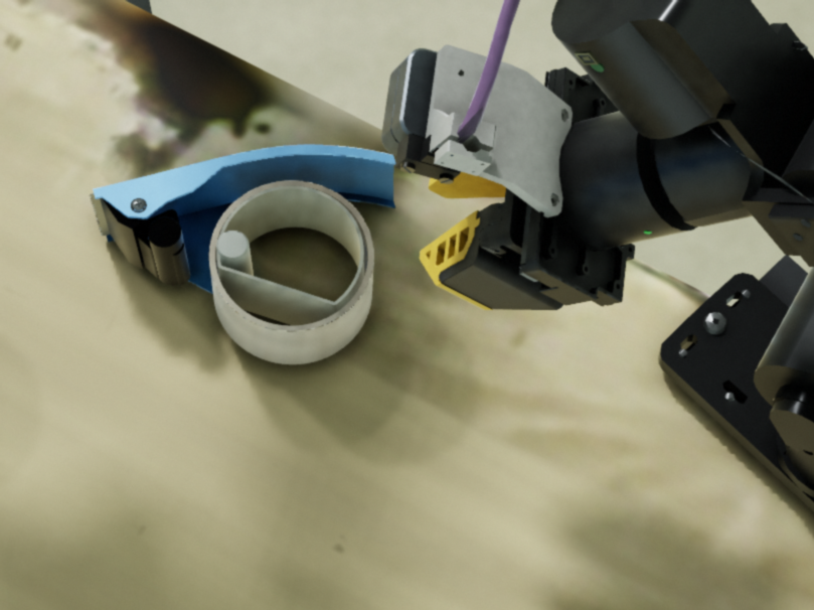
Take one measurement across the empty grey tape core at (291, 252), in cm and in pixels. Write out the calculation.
Physical span ≈ 9.4 cm
Endpoints: (291, 180), (291, 364)
Span in pixels = 364 - 180 = 184 px
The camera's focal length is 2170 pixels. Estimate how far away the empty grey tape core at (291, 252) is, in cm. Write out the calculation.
Distance from the camera = focal length × physical span / span in pixels = 2170 × 9.4 / 184 = 110.9 cm
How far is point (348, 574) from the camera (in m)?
1.08
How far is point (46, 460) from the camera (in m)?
1.10
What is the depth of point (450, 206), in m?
1.16
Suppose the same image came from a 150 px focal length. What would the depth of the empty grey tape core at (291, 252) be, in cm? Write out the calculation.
Distance from the camera = focal length × physical span / span in pixels = 150 × 9.4 / 184 = 7.7 cm
